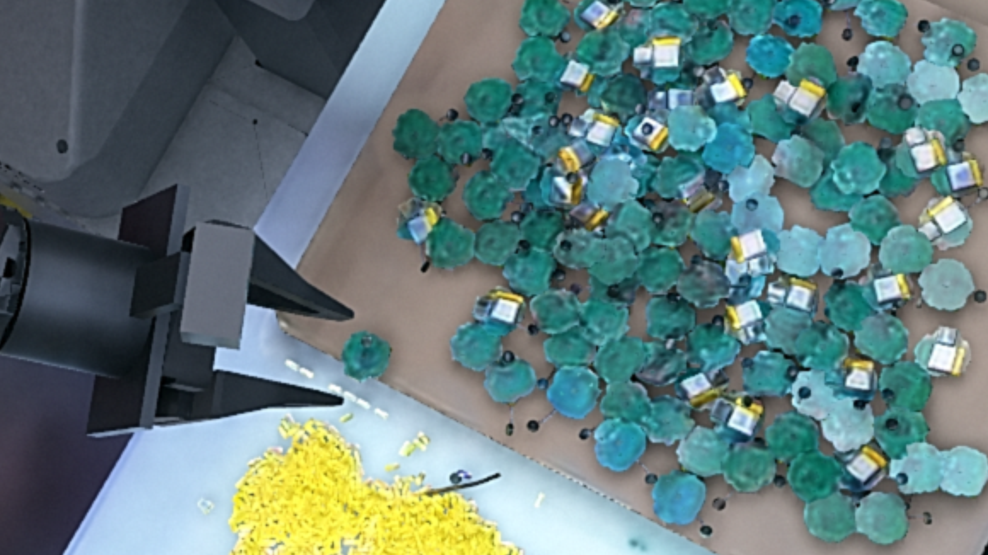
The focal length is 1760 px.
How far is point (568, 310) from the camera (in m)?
0.87
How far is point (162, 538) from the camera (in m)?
0.92
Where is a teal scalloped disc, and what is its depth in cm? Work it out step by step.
Position in the image: (828, 370)
Endpoints: (789, 376), (871, 362)
Size in the image = sqrt((871 - 789)^2 + (376 - 362)^2) = 83 px
Real size ≈ 4.1 cm
Depth = focal length * real size / size in the image = 1760 * 4.1 / 83 = 86.9 cm
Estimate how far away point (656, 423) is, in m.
0.85
